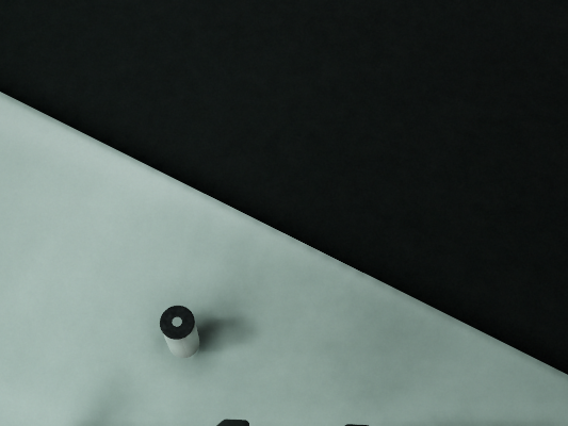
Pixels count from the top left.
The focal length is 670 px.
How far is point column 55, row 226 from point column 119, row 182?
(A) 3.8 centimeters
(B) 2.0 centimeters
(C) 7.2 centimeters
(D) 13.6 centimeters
B
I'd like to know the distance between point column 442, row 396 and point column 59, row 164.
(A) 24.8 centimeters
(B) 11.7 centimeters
B
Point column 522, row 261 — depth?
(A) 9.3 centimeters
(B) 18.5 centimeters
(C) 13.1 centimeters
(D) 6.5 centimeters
B
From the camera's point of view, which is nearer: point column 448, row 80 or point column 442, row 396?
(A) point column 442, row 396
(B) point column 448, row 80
A
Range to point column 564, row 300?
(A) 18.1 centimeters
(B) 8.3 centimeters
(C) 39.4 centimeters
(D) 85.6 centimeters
A
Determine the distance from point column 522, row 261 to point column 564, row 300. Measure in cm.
1.5 centimeters
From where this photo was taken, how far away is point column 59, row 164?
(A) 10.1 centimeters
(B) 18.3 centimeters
B
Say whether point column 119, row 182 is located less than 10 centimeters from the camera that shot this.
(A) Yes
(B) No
B
